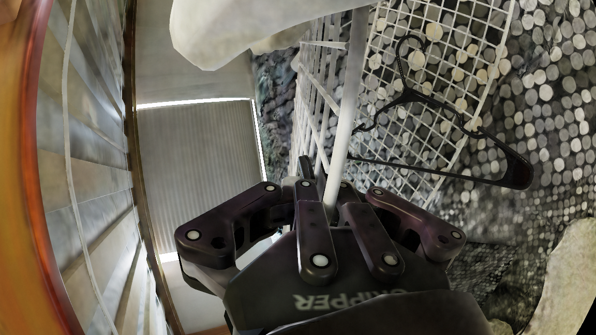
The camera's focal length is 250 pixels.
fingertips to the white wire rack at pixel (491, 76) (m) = 0.301
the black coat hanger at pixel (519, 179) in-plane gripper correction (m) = right: 0.293 / down: 0.031
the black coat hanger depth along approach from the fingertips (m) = 0.022
